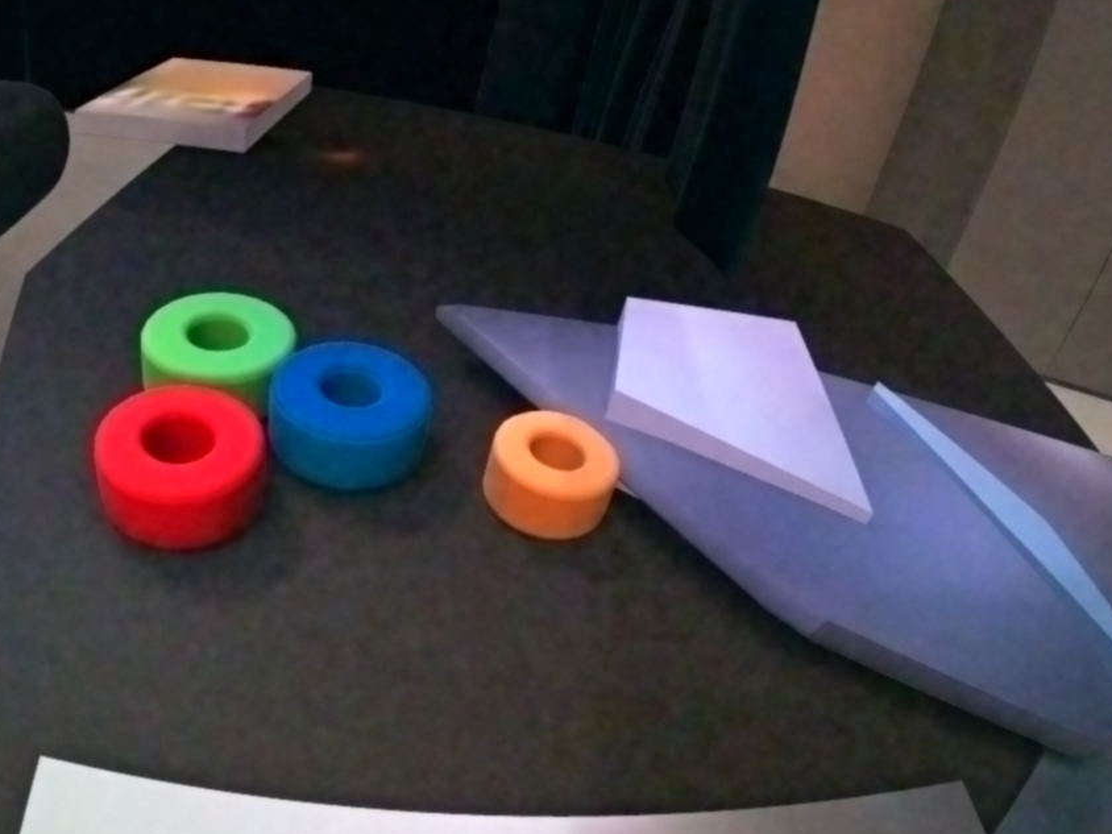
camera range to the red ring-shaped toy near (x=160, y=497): 12.9 centimetres
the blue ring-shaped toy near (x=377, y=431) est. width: 3.5 centimetres
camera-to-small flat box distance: 33.7 centimetres
